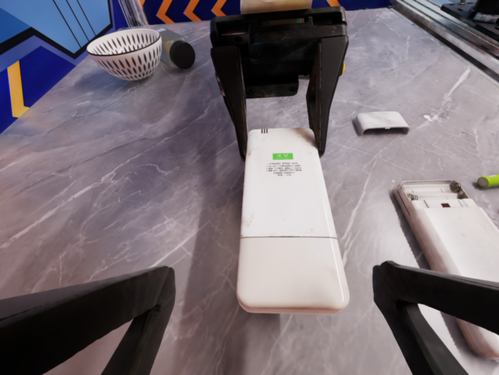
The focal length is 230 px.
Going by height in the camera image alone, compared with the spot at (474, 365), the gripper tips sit higher.
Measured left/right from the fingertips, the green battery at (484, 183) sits 20.4 cm to the right.
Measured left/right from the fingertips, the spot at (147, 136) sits 14.1 cm to the left.
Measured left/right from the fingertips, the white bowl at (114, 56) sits 20.4 cm to the left.
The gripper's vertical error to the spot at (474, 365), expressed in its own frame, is 7.4 cm down.
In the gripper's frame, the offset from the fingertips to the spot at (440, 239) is 12.9 cm to the right, 1.3 cm down and 7.9 cm forward.
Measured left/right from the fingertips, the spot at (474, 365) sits 12.2 cm to the right.
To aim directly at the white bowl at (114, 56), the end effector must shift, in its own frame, up.
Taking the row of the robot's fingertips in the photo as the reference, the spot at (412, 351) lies below it.
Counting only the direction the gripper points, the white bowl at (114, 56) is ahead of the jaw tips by 27.8 cm.
